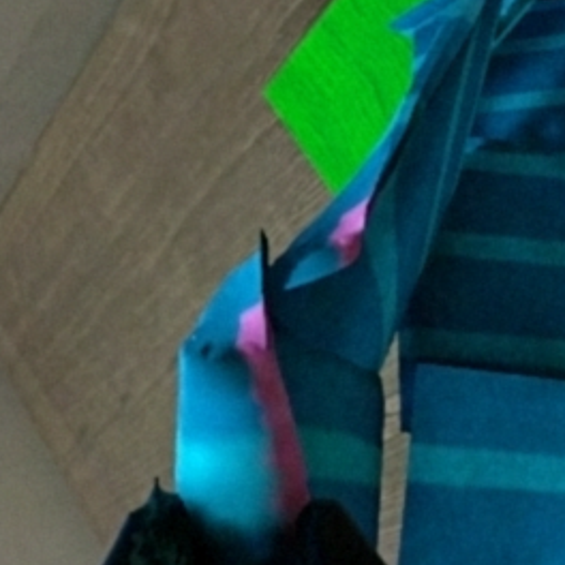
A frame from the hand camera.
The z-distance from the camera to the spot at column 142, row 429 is 786 mm.
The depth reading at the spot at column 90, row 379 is 829 mm.
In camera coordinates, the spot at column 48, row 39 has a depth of 617 mm.
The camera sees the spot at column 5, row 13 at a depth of 556 mm.
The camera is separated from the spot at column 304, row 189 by 550 mm.
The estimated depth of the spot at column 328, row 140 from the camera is 430 mm.
